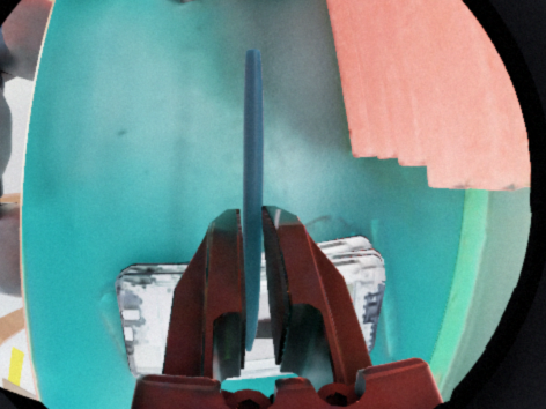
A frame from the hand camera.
Q: Length of the straight line joining the surface at (x=356, y=21) and the screen assembly at (x=341, y=243)? Use metres. Answer in a sentence.
A: The straight-line distance between the surface at (x=356, y=21) and the screen assembly at (x=341, y=243) is 0.131 m.
Q: Please determine how far apart the surface at (x=474, y=177) and the surface at (x=518, y=123) are. Use metres. Answer in a sentence.
A: The distance from the surface at (x=474, y=177) to the surface at (x=518, y=123) is 0.026 m.
Q: Determine whether the surface at (x=2, y=327) or the screen assembly at (x=341, y=243) is closer to the camera. Answer in a sentence.
A: Out of the surface at (x=2, y=327) and the screen assembly at (x=341, y=243), closest to the camera is the screen assembly at (x=341, y=243).
Q: Of the surface at (x=474, y=177) and the surface at (x=518, y=123), which has the smaller depth? Answer in a sentence.
A: Depth-wise, of the surface at (x=474, y=177) and the surface at (x=518, y=123), the nearer is the surface at (x=518, y=123).
Q: Estimate how far from the lens the surface at (x=122, y=277) is. Use metres. Answer in a sentence.
A: The estimated depth of the surface at (x=122, y=277) from the camera is 0.157 m.
Q: Can you tell if the surface at (x=420, y=396) is closer to the camera than the surface at (x=338, y=38)? Write 1 for yes and 0 for no.
A: 1
Q: the surface at (x=356, y=21) further than 0.06 m from cam
Write 1 for yes and 0 for no.
A: 1
